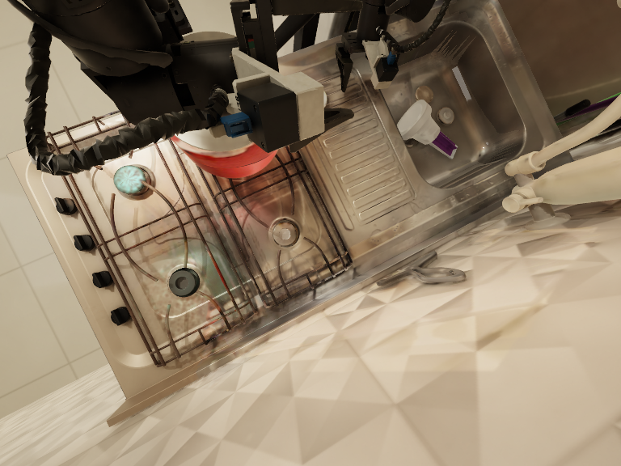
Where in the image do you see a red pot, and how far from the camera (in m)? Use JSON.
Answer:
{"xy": [249, 163], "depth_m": 0.414}

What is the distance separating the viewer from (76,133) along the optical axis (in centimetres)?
48.2

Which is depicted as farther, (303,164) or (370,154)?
(370,154)

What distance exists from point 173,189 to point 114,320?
0.924 feet

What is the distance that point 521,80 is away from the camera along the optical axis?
645 millimetres

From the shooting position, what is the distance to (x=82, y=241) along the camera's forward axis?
18.40 inches

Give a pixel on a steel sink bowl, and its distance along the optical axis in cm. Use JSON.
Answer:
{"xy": [500, 105], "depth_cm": 67.3}

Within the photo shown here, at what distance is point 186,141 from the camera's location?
347 mm

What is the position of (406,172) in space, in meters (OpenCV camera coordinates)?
(0.233, -0.147, 0.586)

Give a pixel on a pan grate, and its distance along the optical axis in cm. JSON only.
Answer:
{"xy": [222, 315], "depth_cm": 46.9}

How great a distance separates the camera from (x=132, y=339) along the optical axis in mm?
482

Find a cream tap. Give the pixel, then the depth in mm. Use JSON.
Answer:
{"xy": [590, 180], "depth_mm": 291}

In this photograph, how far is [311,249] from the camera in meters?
0.54

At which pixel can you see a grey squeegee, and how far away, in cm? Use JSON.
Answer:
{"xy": [411, 269], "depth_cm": 43.9}

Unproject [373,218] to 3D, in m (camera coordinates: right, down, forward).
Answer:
(0.150, -0.033, 0.569)

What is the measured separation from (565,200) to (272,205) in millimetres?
479

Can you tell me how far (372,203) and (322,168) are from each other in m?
0.14

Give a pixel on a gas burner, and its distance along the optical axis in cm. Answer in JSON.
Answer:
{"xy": [179, 280], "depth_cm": 50.1}

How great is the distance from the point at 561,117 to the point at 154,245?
117.0cm

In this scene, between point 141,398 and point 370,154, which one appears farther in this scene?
point 370,154

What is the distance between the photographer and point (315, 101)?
14.7 cm

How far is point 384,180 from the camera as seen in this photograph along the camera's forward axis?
57.8 cm

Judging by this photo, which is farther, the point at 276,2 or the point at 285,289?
the point at 285,289
